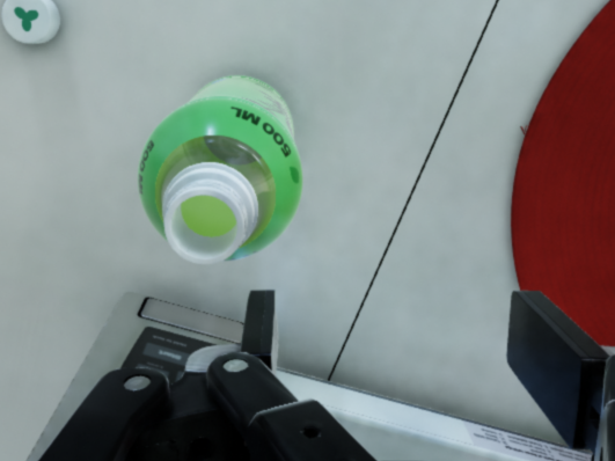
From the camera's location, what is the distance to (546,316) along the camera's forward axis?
148mm

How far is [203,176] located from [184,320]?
7.34 inches

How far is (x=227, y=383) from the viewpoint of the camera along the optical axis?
0.11 meters

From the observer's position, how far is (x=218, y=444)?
0.382 ft

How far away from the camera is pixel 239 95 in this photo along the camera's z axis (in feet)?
0.85

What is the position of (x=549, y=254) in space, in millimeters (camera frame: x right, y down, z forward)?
(157, 15, 413)

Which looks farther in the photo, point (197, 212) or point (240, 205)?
point (197, 212)

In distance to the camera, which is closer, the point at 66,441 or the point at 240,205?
the point at 66,441

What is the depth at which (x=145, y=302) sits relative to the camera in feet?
1.20

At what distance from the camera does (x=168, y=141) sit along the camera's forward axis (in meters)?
0.22

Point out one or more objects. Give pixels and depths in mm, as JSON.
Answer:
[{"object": "white bottle cap", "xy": [41, 27], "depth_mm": 337}, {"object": "green bottle", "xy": [214, 149], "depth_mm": 211}]

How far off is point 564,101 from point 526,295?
26.3 cm

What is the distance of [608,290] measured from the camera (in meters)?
0.42

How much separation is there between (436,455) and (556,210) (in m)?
0.17

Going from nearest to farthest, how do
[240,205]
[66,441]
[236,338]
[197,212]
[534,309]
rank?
[66,441] → [534,309] → [240,205] → [197,212] → [236,338]

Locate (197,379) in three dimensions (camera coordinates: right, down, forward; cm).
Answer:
(-2.3, 3.0, 12.4)

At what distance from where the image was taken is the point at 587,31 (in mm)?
369
